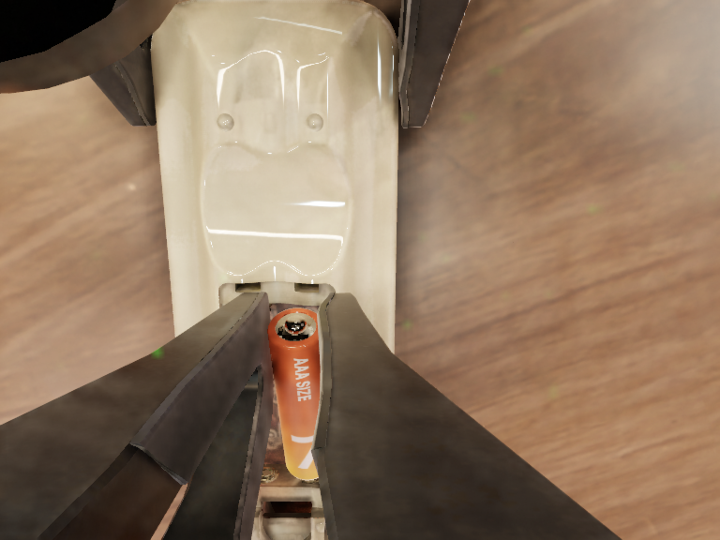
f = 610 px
Distance of the spot at (86, 137) from the lens in centimeters? A rough figure will do.
Around 14cm.
Distance of the spot at (151, 284) from the lens in centimeters? A rough figure will do.
Around 15cm.
Distance of the spot at (62, 456) from the lens in centimeters? A rough figure will do.
Around 5cm.
Distance of the spot at (715, 186) from the lens in centimeters? A rough figure will do.
Around 14cm.
Distance of the spot at (352, 299) from the lens in centimeters? A rough figure will do.
Around 10cm.
Distance of the spot at (518, 383) from the lens in centimeters? A rough figure will do.
Around 16cm.
If I'm looking through this camera, how far away is the spot at (660, 44) in centimeters? A rough figure will do.
Around 13cm.
Using depth, how far is the spot at (518, 383) from the spot at (151, 284) in centimeters? A rough figure will do.
Around 10cm.
